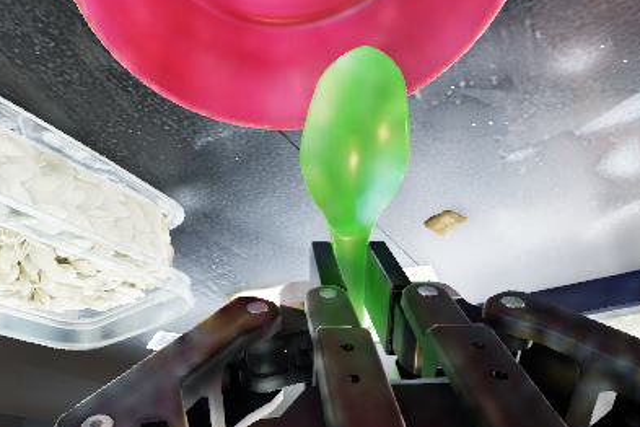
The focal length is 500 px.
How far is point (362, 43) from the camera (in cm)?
18.0
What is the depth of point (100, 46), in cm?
20.7
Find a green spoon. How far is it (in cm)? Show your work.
Pixel: (350, 129)
Edges: (301, 169), (394, 194)
Size in the image = √((394 - 301)² + (194 - 169)²) = 96 px
Actual size ≈ 3.1 cm
Distance = focal length · actual size / size in the image = 500 · 3.1 / 96 = 16.1 cm
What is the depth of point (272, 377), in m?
0.12
